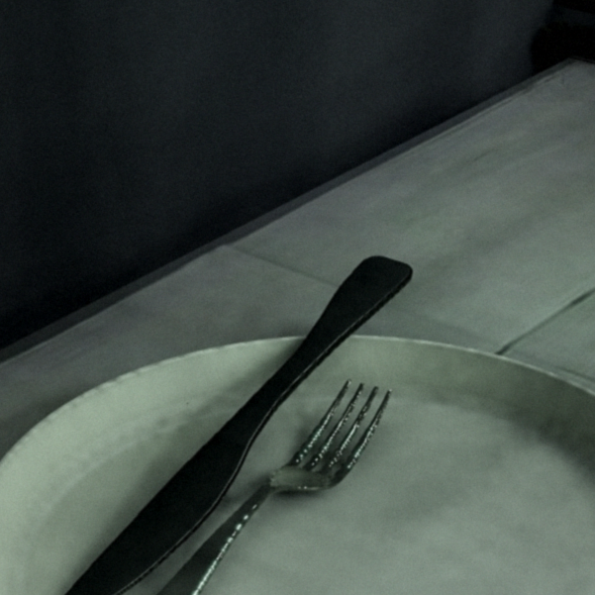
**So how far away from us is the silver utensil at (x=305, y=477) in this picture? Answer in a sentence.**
The camera's distance to the silver utensil at (x=305, y=477) comes out to 0.724 m.

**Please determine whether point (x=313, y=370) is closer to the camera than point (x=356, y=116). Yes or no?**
yes

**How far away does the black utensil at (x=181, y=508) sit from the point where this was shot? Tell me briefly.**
The depth of the black utensil at (x=181, y=508) is 0.697 m.

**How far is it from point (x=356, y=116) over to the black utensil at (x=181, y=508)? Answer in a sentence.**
The distance of point (x=356, y=116) from the black utensil at (x=181, y=508) is about 0.387 m.

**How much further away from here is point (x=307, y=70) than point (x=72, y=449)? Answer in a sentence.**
Point (x=307, y=70) is more remote from the camera than point (x=72, y=449) by 0.251 m.

